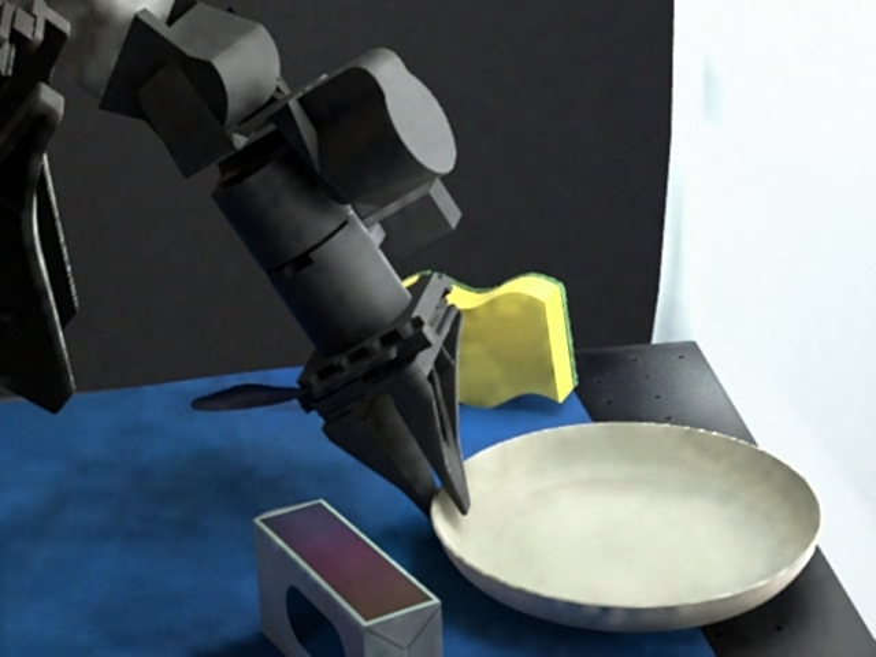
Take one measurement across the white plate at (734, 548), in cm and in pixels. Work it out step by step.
Physical size ≈ 19.7 cm
Edges: (434, 527), (822, 527)
Size in the image = 822 − 434 = 388 px
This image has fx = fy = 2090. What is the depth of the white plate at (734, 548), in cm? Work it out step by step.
Distance = focal length × physical size ÷ size in the image = 2090 × 19.7 ÷ 388 = 106.1 cm
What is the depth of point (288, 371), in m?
1.299
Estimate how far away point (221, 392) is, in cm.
128.1
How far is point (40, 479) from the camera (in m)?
1.174
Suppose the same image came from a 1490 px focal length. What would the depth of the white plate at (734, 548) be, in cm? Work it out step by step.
Distance = focal length × physical size ÷ size in the image = 1490 × 19.7 ÷ 388 = 75.7 cm
